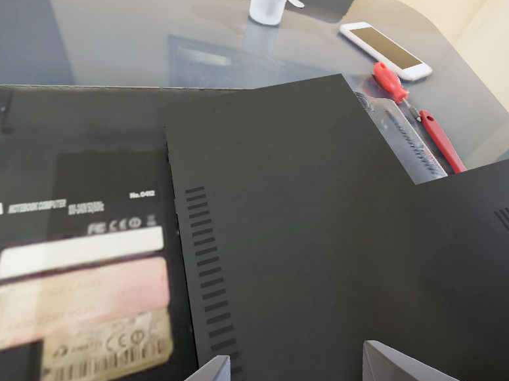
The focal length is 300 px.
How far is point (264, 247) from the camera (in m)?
0.121
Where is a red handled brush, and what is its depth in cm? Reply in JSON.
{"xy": [430, 125], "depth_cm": 34.7}
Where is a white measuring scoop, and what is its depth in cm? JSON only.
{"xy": [261, 4], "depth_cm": 39.8}
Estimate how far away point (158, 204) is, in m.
0.161
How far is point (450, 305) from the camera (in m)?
0.111
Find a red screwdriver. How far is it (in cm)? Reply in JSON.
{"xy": [379, 72], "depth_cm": 38.0}
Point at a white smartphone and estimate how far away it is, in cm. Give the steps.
Location: (406, 62)
Edges: (346, 24), (422, 77)
Size in the image = √((422 − 346)² + (77 − 24)²) = 93 px
Actual size ≈ 14.7 cm
Depth = focal length × actual size ÷ size in the image = 300 × 14.7 ÷ 93 = 47.4 cm
